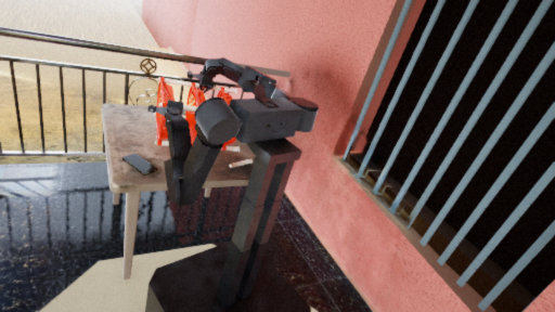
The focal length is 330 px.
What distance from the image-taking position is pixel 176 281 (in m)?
1.54

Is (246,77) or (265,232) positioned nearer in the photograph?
(265,232)

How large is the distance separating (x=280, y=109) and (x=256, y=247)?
60.8 centimetres

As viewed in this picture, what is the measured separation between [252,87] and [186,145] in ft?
1.15

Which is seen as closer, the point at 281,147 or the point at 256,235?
the point at 281,147

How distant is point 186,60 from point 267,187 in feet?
4.72

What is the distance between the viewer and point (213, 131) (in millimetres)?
1036

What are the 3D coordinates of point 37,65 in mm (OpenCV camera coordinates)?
(-1392, -525, 1913)

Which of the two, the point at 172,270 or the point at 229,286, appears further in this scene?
the point at 172,270

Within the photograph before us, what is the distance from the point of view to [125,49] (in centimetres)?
205.9

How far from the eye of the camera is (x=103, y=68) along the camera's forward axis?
2077 mm

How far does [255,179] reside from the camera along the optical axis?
47.27 inches

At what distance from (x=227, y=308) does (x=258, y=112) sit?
935 mm

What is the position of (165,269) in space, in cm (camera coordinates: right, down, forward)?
(-53.7, 54.2, 158.0)

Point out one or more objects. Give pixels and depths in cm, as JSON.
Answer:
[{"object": "black smartphone", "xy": [143, 168], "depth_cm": 147.8}, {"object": "metal railing", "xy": [127, 73], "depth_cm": 215.4}]

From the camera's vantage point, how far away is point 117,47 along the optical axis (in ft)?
6.68

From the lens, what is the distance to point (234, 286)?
143.3cm

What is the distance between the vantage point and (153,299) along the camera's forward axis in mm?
1478
